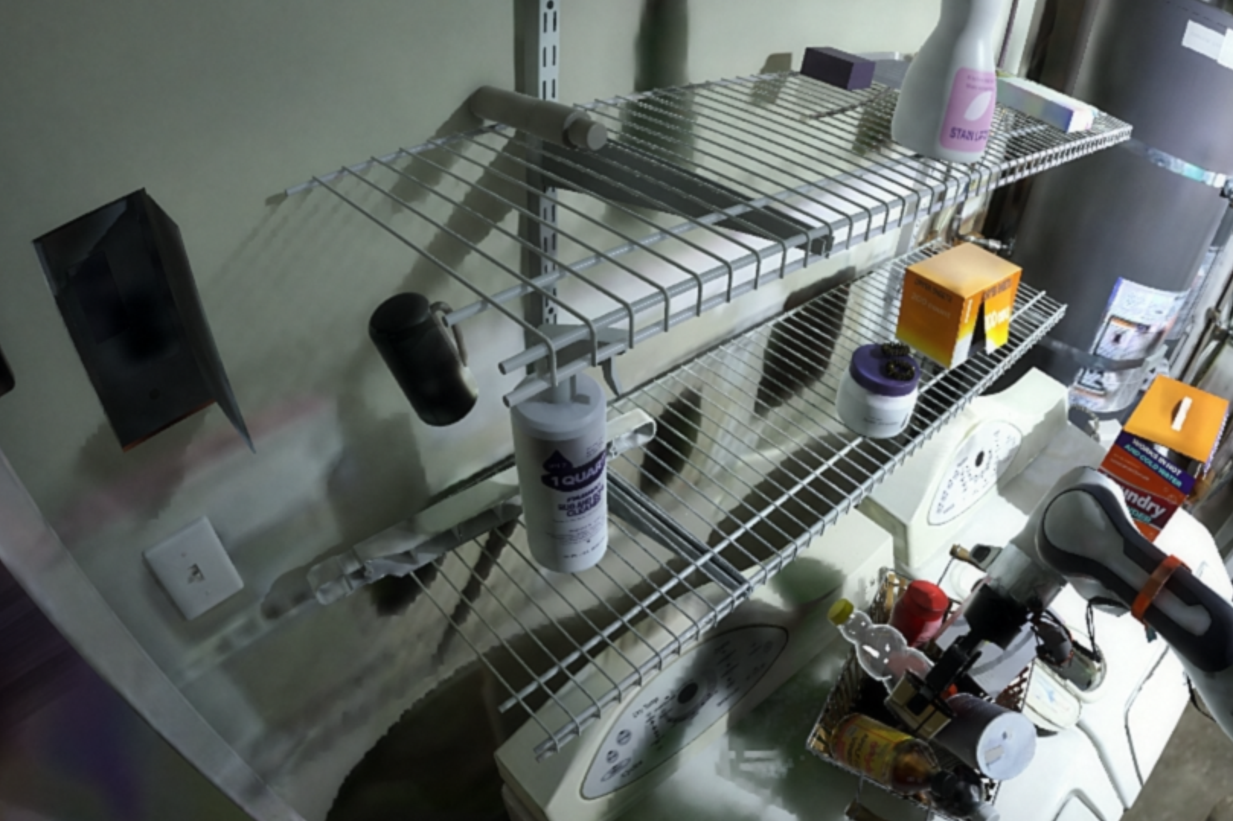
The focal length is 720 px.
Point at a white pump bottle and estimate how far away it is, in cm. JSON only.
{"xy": [547, 457], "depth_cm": 58.7}
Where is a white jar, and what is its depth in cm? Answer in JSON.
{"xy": [881, 415], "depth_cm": 85.1}
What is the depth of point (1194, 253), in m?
1.246
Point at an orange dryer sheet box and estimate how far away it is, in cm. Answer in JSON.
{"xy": [974, 281], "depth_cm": 94.1}
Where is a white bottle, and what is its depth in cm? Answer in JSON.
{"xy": [956, 102], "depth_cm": 53.1}
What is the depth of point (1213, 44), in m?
0.906
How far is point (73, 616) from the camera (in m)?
0.490
